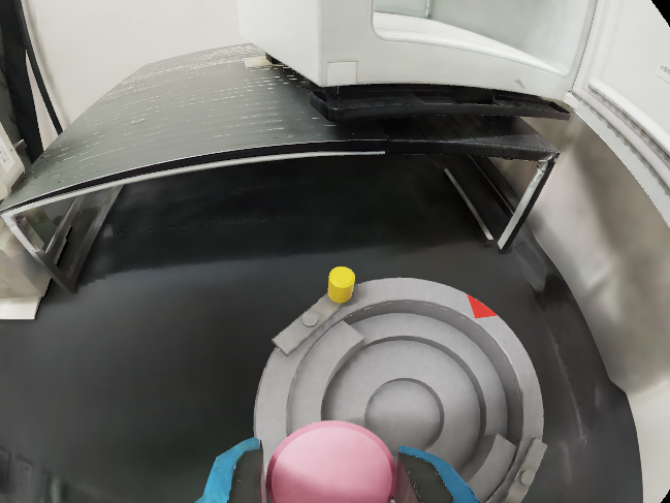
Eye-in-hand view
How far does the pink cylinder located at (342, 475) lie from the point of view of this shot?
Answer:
It's roughly 10.7 cm from the lens.
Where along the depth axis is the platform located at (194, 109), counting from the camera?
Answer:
About 24.8 cm.
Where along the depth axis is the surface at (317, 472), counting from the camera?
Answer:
10.7 cm or so.
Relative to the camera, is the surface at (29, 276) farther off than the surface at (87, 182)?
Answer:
Yes.
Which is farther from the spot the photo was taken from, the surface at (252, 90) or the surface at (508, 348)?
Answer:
Probably the surface at (252, 90).
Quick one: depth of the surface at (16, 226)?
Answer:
Maybe 17.3 cm.
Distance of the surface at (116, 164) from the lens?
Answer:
The surface at (116, 164) sits about 18.5 cm away.
